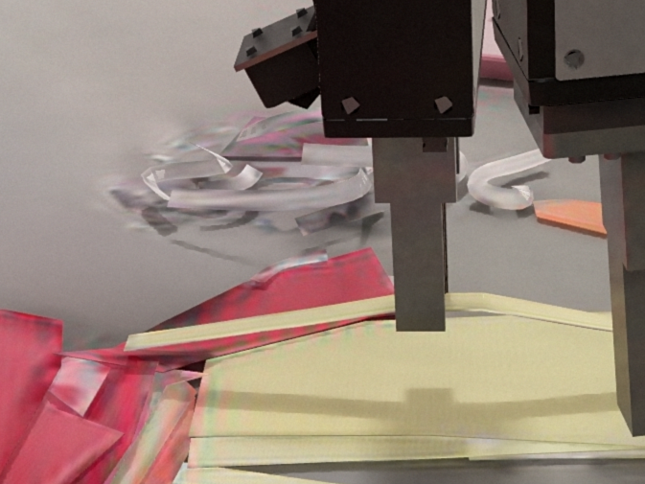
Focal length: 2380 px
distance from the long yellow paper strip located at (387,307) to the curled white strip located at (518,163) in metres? 0.177
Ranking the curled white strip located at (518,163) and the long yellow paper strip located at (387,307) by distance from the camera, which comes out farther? curled white strip
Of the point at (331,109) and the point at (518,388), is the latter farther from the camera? Yes.
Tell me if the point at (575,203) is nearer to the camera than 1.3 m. Yes.
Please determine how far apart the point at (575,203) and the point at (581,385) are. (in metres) 0.145
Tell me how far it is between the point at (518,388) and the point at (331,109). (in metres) 0.150
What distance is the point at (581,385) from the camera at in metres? 0.787
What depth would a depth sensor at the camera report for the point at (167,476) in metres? 0.750
